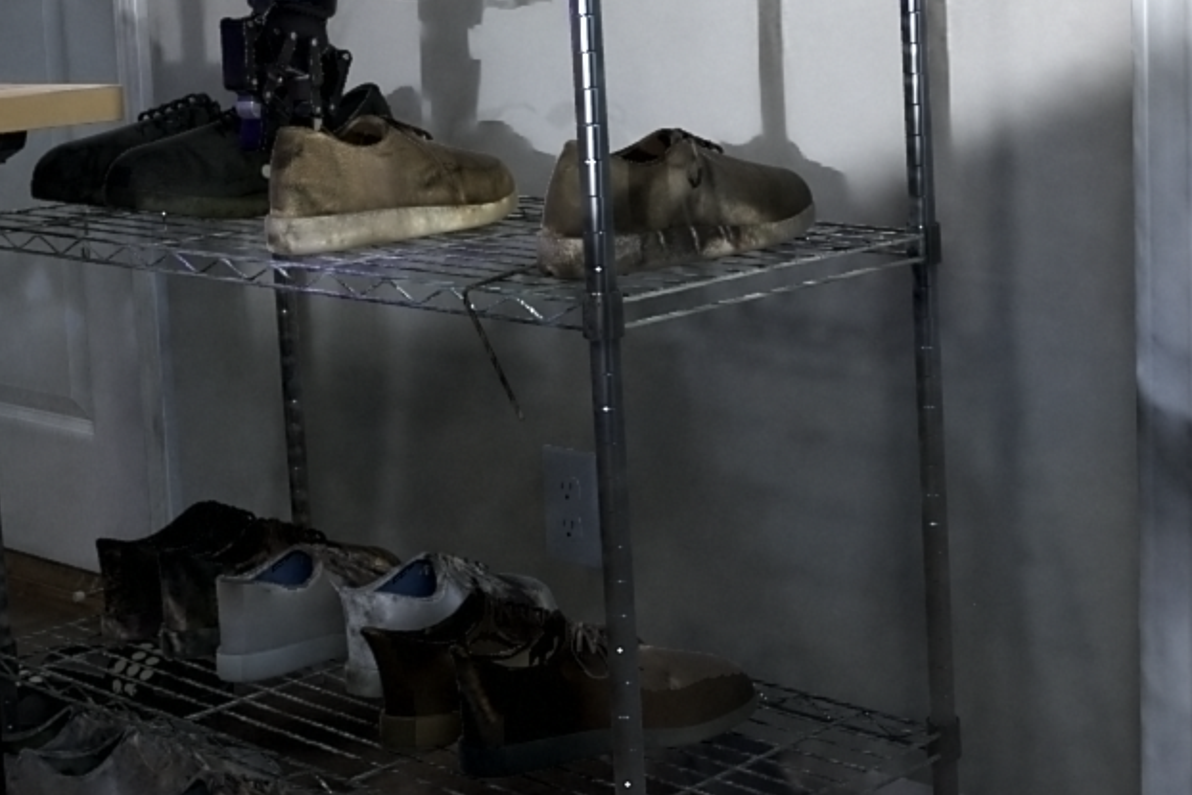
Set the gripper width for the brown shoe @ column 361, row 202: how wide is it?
The breadth of the brown shoe @ column 361, row 202 is about 0.1 meters.

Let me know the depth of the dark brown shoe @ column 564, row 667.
In this image, the depth of the dark brown shoe @ column 564, row 667 is roughly 1.9 meters.

